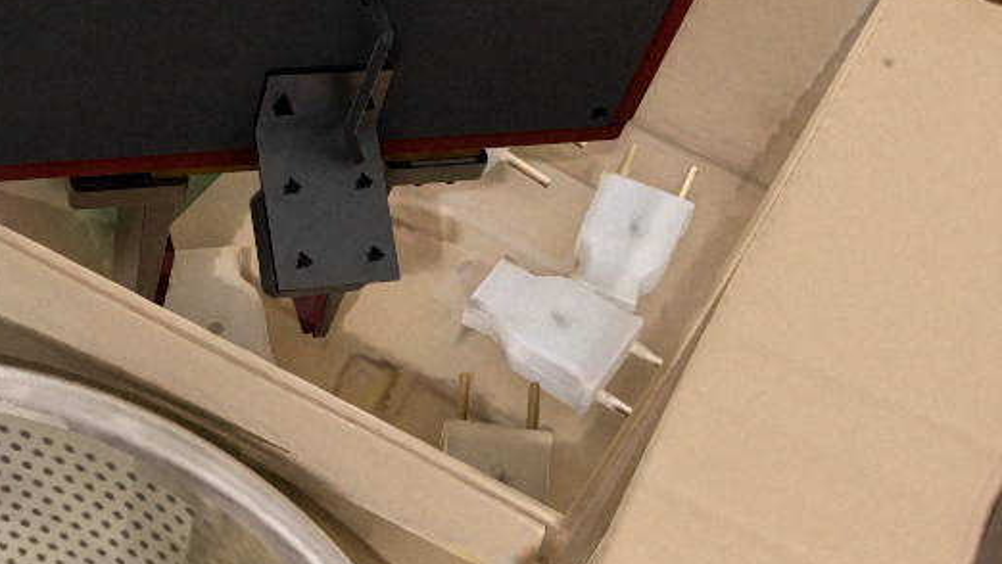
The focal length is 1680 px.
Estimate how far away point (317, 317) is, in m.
0.441
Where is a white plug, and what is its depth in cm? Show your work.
Location: (553, 332)
Opposite edges: (480, 284), (615, 370)
Size in pixels = √((615 - 480)² + (370 - 284)²) = 160 px
Real size ≈ 4.4 cm
Distance from the camera = focal length × real size / size in pixels = 1680 × 4.4 / 160 = 46.2 cm
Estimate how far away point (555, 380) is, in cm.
45.0
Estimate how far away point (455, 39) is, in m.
0.350
